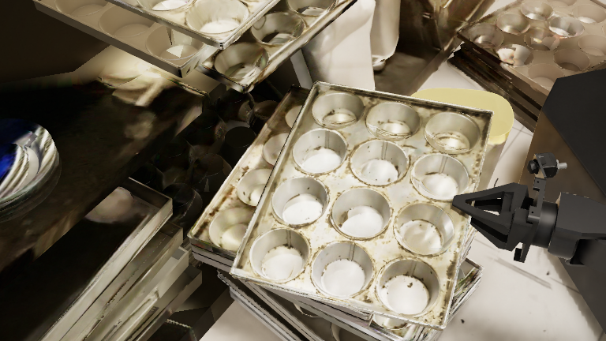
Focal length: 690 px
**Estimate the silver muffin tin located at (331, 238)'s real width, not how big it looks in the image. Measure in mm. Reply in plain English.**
From the image, the width of the silver muffin tin located at (331, 238) is estimated at 268 mm.

